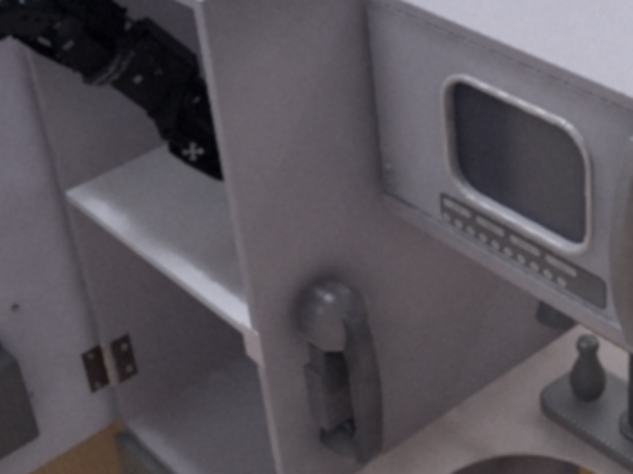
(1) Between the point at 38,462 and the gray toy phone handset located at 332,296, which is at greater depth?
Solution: point at 38,462
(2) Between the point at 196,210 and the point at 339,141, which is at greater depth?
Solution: point at 196,210
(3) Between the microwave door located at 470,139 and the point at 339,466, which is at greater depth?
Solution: point at 339,466
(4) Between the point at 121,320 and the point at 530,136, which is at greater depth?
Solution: point at 121,320
